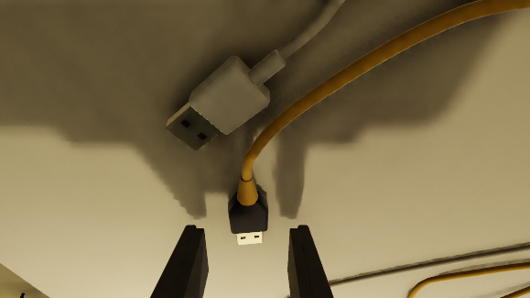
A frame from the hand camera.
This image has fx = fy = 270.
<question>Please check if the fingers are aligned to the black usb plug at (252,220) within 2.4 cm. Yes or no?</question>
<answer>Yes</answer>
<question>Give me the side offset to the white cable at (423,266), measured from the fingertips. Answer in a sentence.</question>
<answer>In the left-right direction, the white cable at (423,266) is displaced from the claw by 9.8 cm right.</answer>
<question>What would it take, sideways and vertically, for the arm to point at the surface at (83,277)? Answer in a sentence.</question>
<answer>Aiming the tool tip at the surface at (83,277) without moving forward requires 10.6 cm left and 5.9 cm down.</answer>
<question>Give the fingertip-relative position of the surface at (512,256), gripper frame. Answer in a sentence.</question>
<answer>The arm brings its fingertips to the surface at (512,256) by translating the gripper 14.6 cm right, 3.4 cm down and 3.1 cm forward.</answer>
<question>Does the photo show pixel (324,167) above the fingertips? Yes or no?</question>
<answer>Yes.</answer>
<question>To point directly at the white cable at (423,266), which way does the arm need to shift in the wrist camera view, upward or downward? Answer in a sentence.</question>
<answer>To face the white cable at (423,266) head-on, the arm should shift in its camera frame down.</answer>
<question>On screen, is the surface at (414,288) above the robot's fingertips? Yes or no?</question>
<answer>No.</answer>
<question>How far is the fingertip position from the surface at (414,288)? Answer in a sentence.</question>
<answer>The distance from the fingertips to the surface at (414,288) is 13.8 cm.</answer>
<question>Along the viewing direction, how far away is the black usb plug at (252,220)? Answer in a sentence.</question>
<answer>The photo places the black usb plug at (252,220) at a depth of 10.8 cm.</answer>
